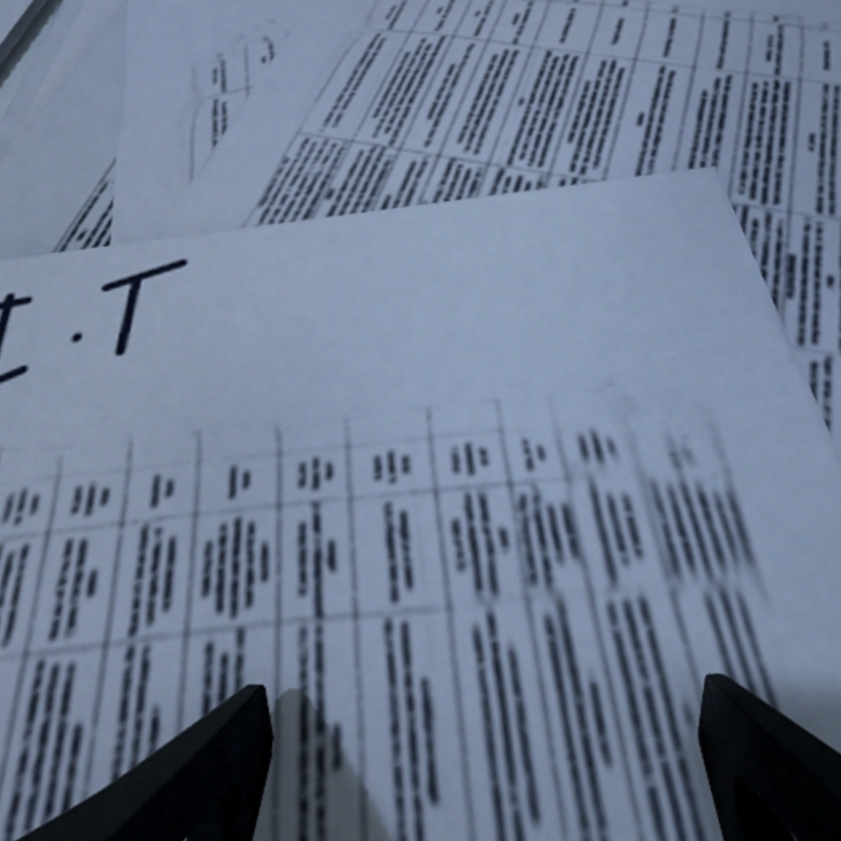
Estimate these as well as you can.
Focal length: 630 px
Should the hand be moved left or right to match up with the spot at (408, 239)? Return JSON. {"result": "left"}
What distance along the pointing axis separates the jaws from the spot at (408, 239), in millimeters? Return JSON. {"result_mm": 85}
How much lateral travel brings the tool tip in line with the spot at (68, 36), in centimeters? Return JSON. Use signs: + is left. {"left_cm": 15.3}
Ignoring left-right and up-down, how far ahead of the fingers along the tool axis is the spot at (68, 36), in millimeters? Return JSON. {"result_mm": 180}
